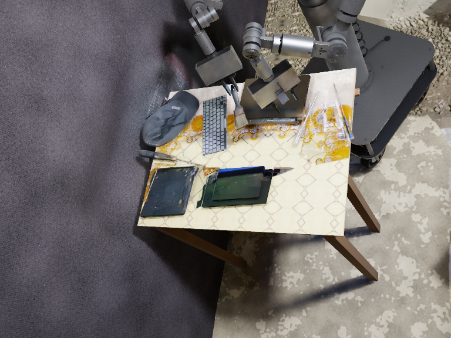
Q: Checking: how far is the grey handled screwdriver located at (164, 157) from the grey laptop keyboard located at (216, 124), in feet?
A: 0.8
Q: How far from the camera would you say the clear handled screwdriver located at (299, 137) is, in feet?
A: 5.1
